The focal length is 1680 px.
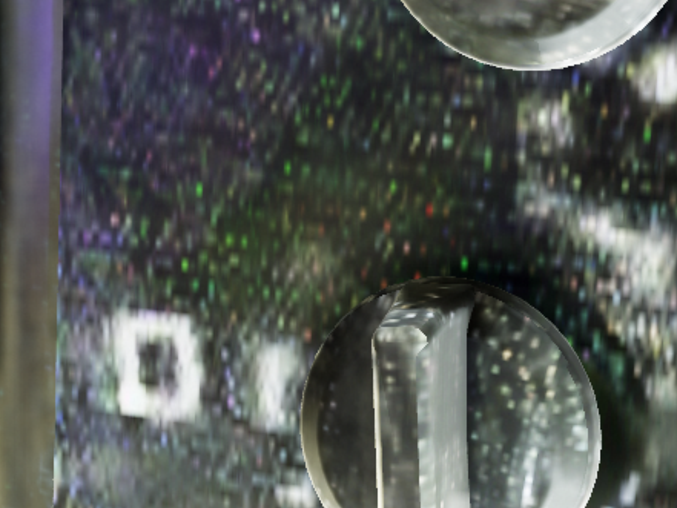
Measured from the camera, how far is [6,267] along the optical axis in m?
0.263

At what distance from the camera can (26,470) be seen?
26.8cm

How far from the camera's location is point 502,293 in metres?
0.234

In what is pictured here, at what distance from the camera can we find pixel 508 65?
23.1cm

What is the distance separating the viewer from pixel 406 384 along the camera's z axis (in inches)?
8.52

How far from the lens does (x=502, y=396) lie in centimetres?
22.9

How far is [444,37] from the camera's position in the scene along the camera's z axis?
0.232m

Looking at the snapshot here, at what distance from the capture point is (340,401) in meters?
0.237

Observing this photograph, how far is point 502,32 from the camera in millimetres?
227

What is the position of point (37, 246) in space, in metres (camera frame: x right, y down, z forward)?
(-0.047, -0.001, 0.261)
